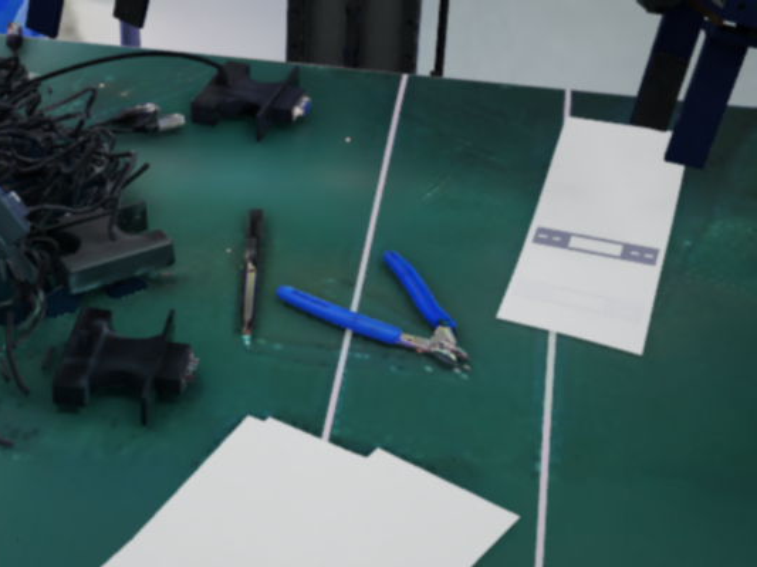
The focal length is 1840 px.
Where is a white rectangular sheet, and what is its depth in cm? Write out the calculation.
Location: (612, 313)
Edge pixels: (515, 285), (643, 313)
Size in the image = √((643 - 515)² + (313 - 285)²) = 131 px
Real size ≈ 8.5 cm
Depth = focal length × real size / size in the image = 1840 × 8.5 / 131 = 119.4 cm
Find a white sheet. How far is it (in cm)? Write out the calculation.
Location: (619, 206)
Edge pixels: (535, 212), (665, 245)
Size in the image = √((665 - 535)² + (245 - 212)²) = 134 px
Real size ≈ 9.3 cm
Depth = focal length × real size / size in the image = 1840 × 9.3 / 134 = 127.7 cm
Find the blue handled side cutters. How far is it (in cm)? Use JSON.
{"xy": [446, 336], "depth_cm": 115.4}
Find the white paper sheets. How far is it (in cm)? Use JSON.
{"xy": [443, 535], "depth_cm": 101.1}
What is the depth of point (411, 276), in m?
1.203
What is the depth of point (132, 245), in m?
1.187
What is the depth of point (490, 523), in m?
1.019
